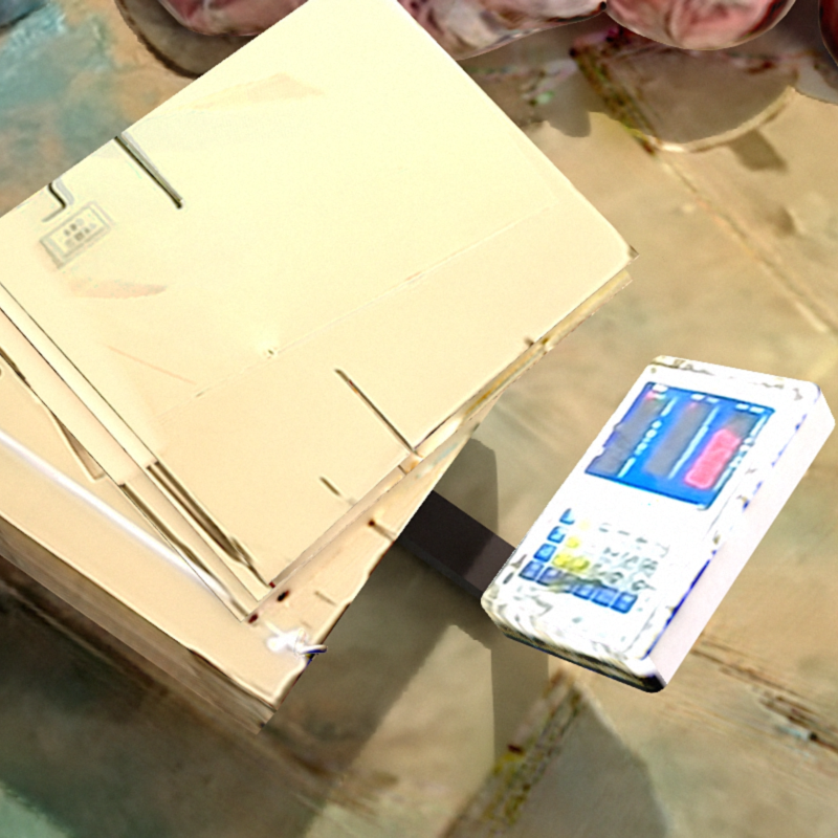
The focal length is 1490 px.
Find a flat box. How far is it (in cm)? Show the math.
Pixel: (292, 250)
Endpoints: (168, 99), (450, 417)
Span in the image = √((450 − 168)² + (417 − 99)²) = 425 px
Actual span ≈ 32.6 cm
Distance from the camera = focal length × actual span / span in the image = 1490 × 32.6 / 425 = 114.3 cm
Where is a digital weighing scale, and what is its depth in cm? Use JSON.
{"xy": [594, 599], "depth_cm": 95.7}
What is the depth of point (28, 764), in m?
1.235
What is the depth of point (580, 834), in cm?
128.3
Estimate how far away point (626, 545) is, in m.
0.974
